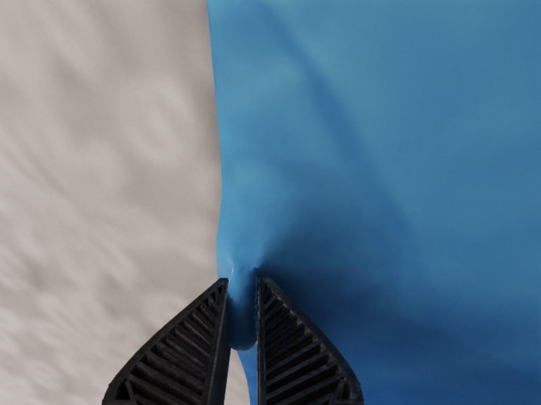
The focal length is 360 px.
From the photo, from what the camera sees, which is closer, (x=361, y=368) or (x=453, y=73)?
(x=453, y=73)

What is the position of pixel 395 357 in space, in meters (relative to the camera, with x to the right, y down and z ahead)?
(0.048, 0.060, 0.140)

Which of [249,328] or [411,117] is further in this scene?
[249,328]

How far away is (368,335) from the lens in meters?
0.137

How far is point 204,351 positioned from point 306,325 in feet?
0.094

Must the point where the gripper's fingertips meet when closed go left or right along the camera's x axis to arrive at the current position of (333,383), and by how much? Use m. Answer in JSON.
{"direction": "right", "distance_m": 0.024}

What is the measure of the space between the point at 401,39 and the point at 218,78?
0.163 ft

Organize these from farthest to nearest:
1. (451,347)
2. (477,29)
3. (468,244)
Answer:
(451,347) → (468,244) → (477,29)

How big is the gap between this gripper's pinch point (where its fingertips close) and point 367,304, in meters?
0.044

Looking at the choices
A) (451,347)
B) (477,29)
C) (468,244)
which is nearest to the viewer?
(477,29)

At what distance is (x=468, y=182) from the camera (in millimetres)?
99

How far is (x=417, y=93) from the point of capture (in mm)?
92

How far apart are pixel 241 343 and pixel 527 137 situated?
9.9 centimetres

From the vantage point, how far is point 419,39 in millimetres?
86

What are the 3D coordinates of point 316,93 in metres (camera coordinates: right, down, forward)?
(0.013, -0.030, 0.098)

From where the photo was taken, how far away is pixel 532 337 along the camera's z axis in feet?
0.389

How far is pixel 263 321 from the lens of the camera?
10.2cm

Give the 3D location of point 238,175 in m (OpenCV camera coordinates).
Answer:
(-0.010, -0.009, 0.116)

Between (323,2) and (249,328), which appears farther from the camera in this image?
(249,328)

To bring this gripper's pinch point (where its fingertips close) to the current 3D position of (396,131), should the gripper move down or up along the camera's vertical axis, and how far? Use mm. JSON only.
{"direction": "up", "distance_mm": 56}

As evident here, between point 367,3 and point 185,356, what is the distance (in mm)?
100

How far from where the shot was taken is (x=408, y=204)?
10.7cm

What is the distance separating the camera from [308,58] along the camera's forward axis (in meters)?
0.094

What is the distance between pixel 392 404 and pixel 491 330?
2.31 inches

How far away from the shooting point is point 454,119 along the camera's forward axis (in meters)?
0.092

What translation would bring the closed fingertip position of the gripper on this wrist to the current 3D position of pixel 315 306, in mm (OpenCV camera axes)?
(25, 2, 7)
